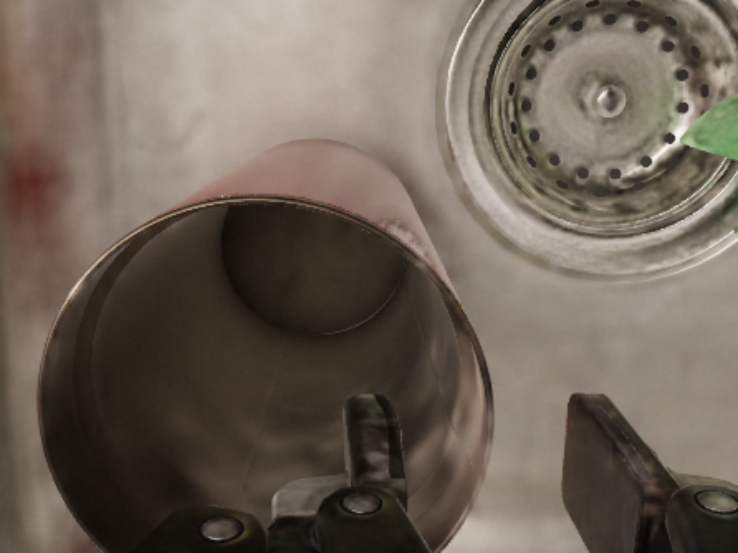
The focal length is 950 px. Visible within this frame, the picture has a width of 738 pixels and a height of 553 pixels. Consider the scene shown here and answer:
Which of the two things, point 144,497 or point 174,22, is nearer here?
point 144,497

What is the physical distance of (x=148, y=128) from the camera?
308mm

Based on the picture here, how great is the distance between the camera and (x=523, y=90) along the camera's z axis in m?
0.328

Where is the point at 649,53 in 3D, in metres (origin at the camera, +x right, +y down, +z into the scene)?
(0.095, -0.076, 0.324)

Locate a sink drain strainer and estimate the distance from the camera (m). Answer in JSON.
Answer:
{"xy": [599, 163], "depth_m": 0.335}

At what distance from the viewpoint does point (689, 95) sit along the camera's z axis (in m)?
0.326

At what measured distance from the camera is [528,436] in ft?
1.091

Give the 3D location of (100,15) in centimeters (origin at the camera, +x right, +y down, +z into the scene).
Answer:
(-8.6, -8.3, 29.7)

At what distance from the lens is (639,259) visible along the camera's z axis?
1.038 ft

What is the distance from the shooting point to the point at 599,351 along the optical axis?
32.3 centimetres

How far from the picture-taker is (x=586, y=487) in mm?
162

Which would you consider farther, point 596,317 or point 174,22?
point 596,317

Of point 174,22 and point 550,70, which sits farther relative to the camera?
point 550,70

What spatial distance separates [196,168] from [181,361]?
82mm

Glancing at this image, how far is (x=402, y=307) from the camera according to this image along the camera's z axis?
11.59 inches

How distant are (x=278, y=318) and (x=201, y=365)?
5.5 centimetres

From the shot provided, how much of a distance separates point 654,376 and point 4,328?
0.708ft

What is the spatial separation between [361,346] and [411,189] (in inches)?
2.14
